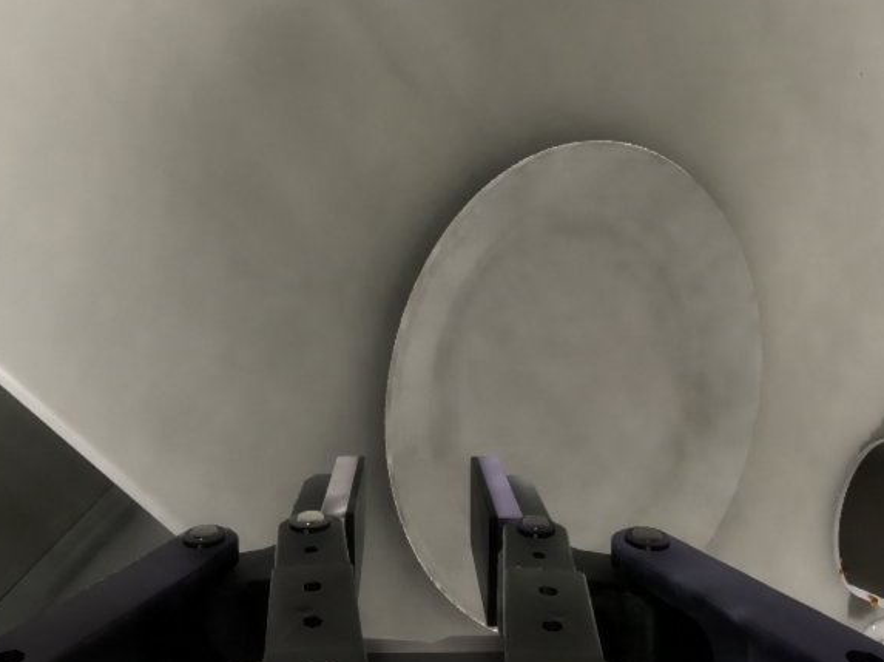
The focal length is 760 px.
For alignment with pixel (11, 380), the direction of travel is left.
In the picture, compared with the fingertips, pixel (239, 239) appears higher.
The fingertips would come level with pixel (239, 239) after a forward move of 5.7 cm.
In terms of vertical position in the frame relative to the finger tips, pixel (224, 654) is further down.
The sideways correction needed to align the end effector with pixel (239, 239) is 5.4 cm left.
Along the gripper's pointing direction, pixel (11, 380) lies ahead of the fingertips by 2.6 cm.
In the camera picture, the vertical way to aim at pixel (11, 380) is up.
